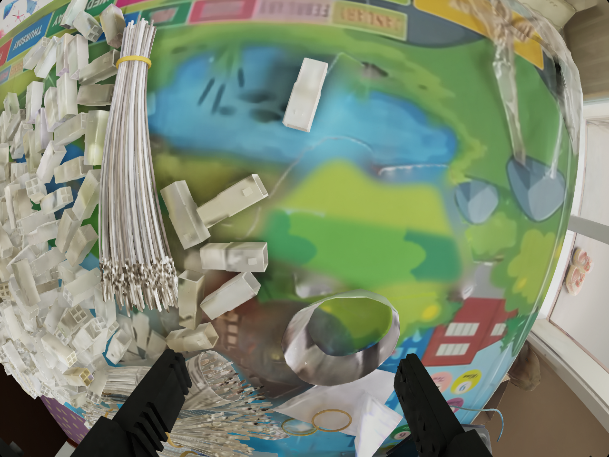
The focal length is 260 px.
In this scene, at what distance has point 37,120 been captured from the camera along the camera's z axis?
0.280ft

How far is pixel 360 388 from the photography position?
11.5cm

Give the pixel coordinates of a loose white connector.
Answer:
(244, 287)

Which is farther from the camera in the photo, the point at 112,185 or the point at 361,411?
the point at 361,411

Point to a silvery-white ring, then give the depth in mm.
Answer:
(318, 362), 111 mm

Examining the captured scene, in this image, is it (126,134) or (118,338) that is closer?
(126,134)

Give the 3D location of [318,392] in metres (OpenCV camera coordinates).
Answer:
(0.007, 0.084, 0.116)

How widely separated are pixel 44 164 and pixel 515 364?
55.51 inches

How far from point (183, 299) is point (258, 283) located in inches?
1.35

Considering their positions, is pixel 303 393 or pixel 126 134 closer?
pixel 126 134

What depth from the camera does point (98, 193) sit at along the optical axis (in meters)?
0.10

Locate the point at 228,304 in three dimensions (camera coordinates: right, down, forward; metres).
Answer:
(-0.032, 0.032, 0.102)

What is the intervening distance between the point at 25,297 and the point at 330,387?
178mm

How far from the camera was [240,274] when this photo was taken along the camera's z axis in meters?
0.10

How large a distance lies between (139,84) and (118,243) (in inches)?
2.67

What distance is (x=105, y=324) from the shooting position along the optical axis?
10.7cm

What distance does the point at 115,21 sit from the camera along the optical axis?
0.243 ft

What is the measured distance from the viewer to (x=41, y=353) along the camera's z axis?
9.5 centimetres

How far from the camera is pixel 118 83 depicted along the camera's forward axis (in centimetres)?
7.8
